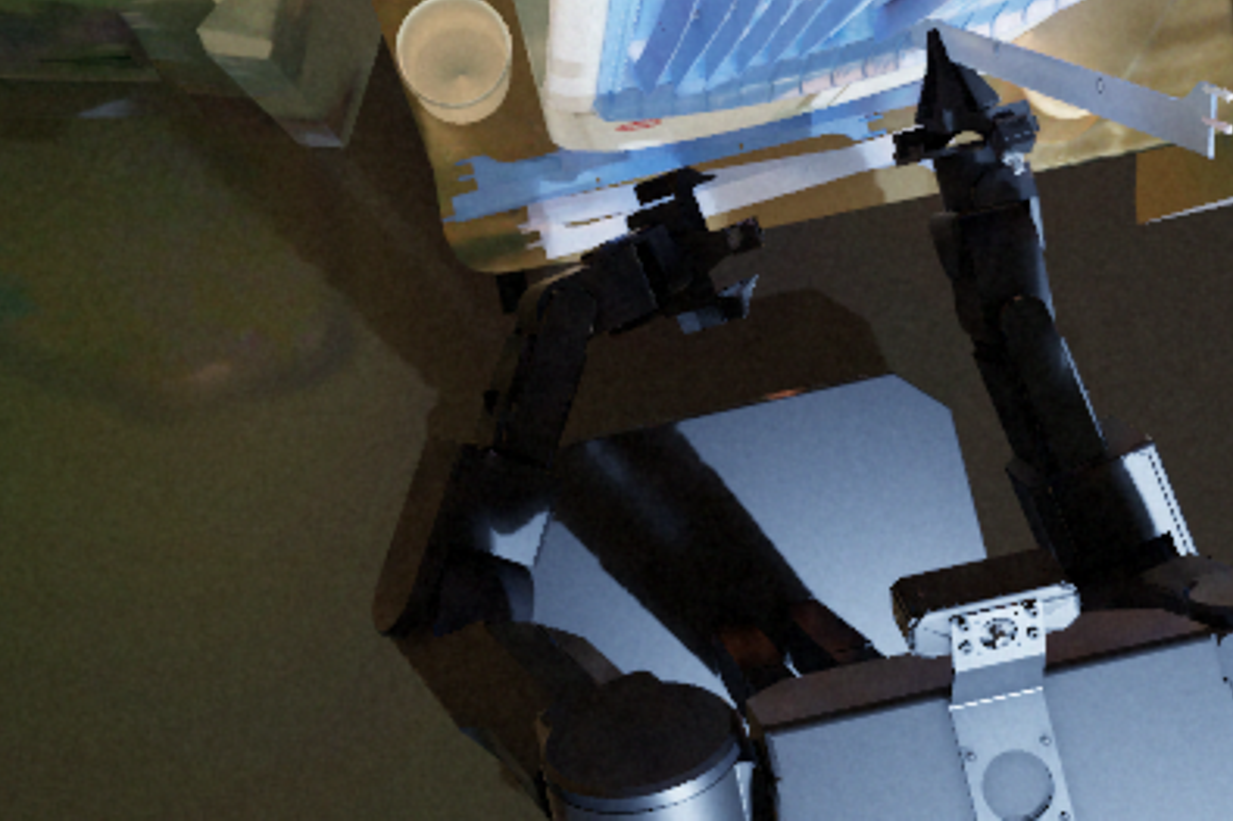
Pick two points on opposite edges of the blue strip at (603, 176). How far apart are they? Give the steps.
True size ≈ 46.7 cm
Endpoints: (453, 207), (870, 121)
Size in pixels = sqrt((870 - 453)^2 + (207 - 121)^2) = 426 px
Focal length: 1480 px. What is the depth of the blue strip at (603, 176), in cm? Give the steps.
Depth = focal length * true size / size in pixels = 1480 * 46.7 / 426 = 162.2 cm
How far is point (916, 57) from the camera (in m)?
1.35
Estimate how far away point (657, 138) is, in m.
1.55
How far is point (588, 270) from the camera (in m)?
1.25
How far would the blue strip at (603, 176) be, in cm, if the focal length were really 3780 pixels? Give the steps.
Depth = focal length * true size / size in pixels = 3780 * 46.7 / 426 = 414.4 cm
